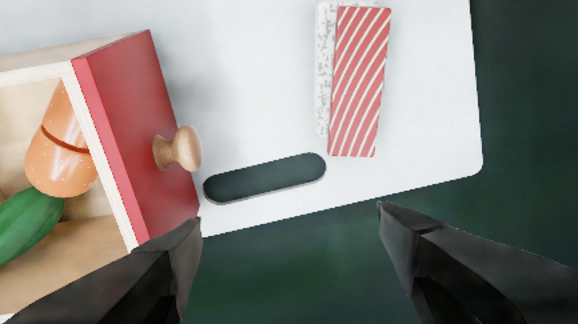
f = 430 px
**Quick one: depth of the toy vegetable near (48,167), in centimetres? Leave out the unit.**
22.5

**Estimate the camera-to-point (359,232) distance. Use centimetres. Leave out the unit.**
30.0

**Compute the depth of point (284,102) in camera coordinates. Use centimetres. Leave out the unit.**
25.6

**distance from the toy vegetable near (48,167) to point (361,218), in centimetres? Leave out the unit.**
19.1

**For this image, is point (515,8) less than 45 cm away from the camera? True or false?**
True

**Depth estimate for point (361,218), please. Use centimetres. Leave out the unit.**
29.5

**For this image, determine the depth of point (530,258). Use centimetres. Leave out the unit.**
9.5

